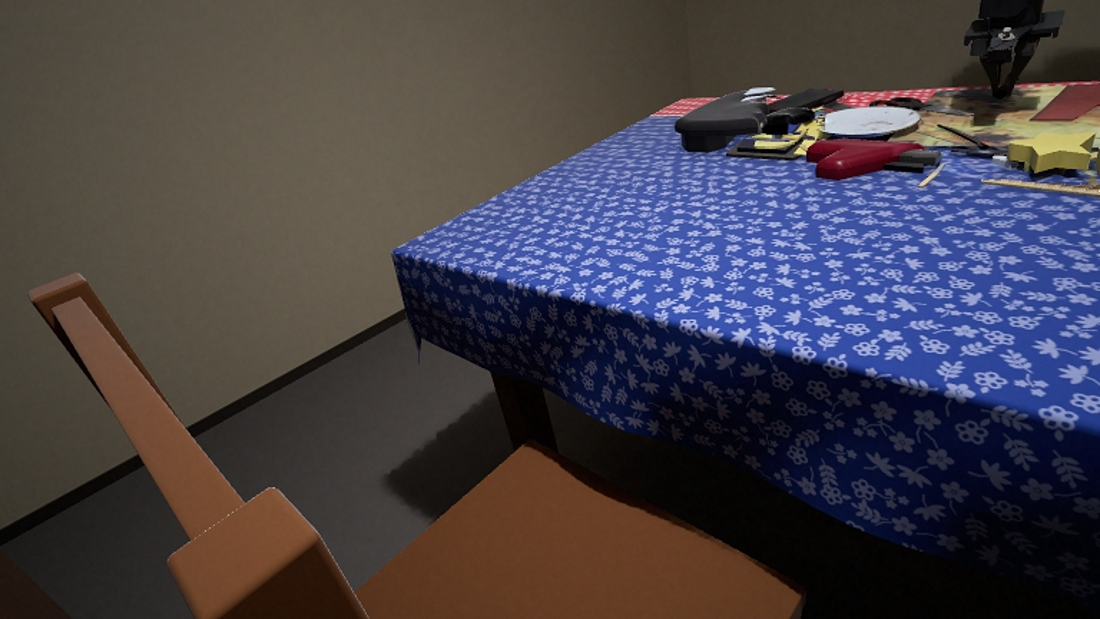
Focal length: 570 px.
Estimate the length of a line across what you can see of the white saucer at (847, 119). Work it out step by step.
Real span: about 14.0 cm
Edges: (825, 121), (919, 121)
Span in pixels = 919 - 825 = 94 px
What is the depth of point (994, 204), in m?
0.62
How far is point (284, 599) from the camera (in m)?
0.16
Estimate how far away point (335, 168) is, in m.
1.94
